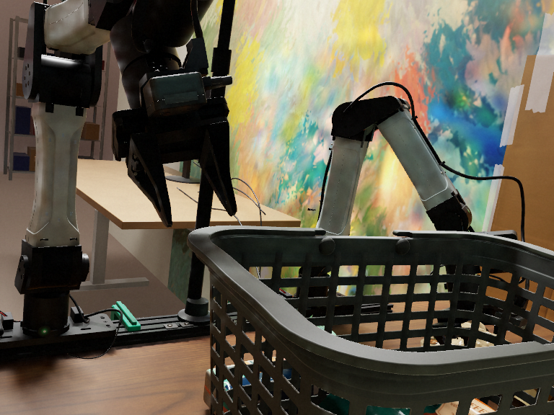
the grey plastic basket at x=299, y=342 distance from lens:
1.0 ft.
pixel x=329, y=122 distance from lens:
6.6 ft.
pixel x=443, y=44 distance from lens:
5.2 ft.
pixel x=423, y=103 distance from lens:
5.4 ft.
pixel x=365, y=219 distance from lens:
6.1 ft.
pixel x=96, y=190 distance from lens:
7.2 ft.
